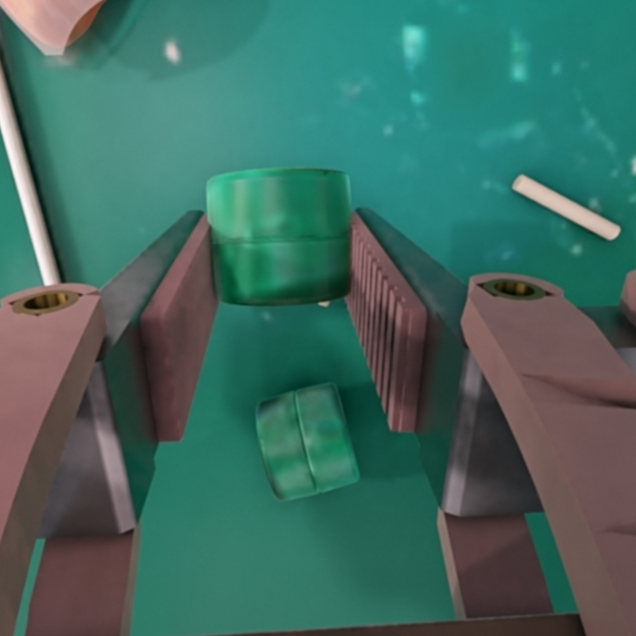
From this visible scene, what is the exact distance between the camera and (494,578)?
0.163 feet

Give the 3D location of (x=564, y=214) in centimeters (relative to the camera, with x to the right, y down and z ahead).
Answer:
(8.2, -3.5, 15.4)

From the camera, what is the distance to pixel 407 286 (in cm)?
6.5

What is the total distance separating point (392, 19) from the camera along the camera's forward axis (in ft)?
0.467

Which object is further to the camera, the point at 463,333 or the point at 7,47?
the point at 7,47

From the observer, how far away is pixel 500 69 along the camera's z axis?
0.148 metres

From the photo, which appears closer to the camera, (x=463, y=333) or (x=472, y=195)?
(x=463, y=333)

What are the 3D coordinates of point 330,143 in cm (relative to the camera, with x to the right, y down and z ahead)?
(0.4, -5.7, 14.8)

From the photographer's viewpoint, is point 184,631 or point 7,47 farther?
point 184,631

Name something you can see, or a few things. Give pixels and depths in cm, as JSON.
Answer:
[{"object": "green cylinder", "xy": [305, 234], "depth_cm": 9.0}, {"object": "long white stick", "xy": [9, 135], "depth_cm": 13.7}]

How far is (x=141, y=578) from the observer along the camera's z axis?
17.5 cm

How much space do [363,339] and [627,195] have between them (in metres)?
0.128

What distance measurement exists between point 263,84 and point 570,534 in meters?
0.150

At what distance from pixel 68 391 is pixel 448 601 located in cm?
19.5

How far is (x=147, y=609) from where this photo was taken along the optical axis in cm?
17.7

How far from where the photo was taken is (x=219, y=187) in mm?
91

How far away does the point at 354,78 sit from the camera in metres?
0.145
